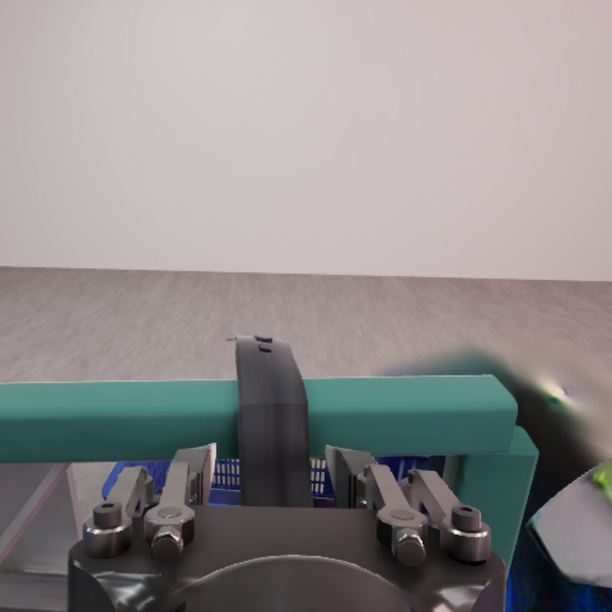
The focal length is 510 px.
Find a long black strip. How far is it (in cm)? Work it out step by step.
Position in the image: (260, 472)
Edge pixels: (238, 424), (307, 418)
Size in the image = √((307 − 238)² + (424 − 418)²) = 69 px
Actual size ≈ 3.1 cm
Distance = focal length × actual size ÷ size in the image = 510 × 3.1 ÷ 69 = 22.9 cm
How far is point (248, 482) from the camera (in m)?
0.221
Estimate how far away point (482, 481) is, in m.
0.254
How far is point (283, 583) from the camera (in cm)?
7.6
